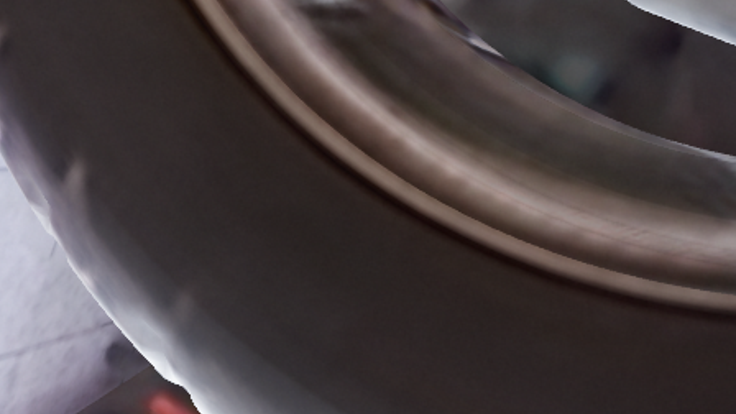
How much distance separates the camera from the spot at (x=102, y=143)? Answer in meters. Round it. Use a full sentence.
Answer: The distance from the camera to the spot at (x=102, y=143) is 0.27 meters.
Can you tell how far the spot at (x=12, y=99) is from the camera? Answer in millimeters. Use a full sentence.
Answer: The distance from the camera to the spot at (x=12, y=99) is 283 millimeters.
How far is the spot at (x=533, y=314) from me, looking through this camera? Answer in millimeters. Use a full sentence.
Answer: From where the picture was taken, the spot at (x=533, y=314) is about 244 millimeters away.
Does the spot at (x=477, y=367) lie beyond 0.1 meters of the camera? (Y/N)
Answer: Y
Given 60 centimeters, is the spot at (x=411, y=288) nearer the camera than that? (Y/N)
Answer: Y
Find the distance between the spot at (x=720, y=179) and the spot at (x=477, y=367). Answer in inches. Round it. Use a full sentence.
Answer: The estimated distance from the spot at (x=477, y=367) to the spot at (x=720, y=179) is 2 inches.
